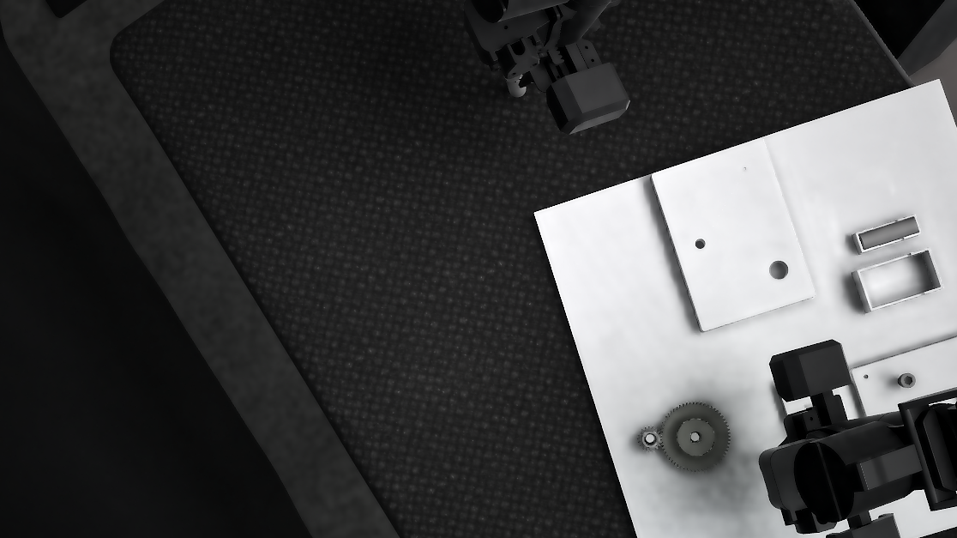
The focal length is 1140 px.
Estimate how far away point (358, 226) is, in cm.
108.0
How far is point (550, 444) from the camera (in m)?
1.049
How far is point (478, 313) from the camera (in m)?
1.063
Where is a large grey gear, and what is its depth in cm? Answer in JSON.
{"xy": [677, 453], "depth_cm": 102.0}
